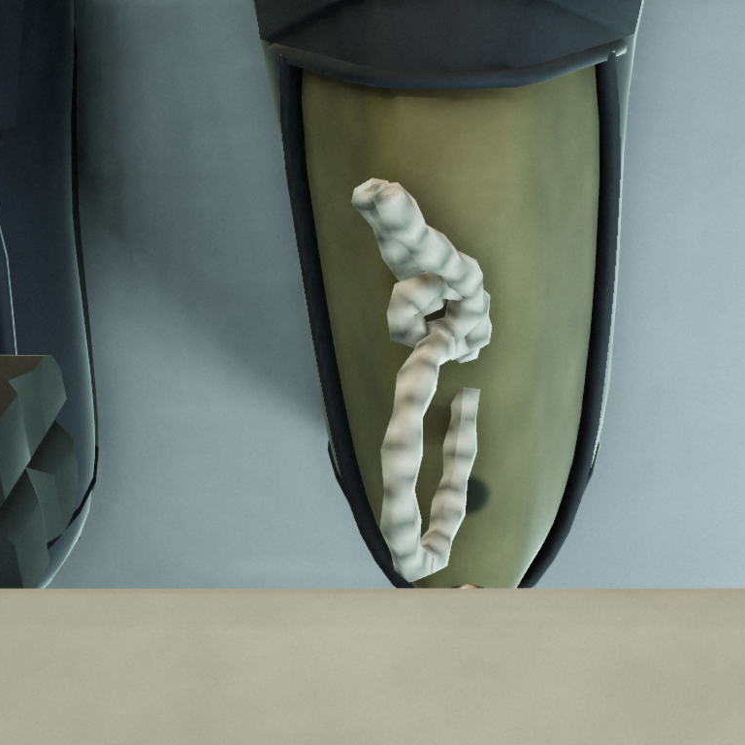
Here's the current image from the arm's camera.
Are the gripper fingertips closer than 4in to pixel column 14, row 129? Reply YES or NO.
NO.
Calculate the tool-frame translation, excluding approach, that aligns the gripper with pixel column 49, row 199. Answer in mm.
83mm left, 21mm down.
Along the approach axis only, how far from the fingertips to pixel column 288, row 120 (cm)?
About 10.5cm.
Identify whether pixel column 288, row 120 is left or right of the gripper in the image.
Left.
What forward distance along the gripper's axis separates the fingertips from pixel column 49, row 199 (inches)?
About 4.9in.
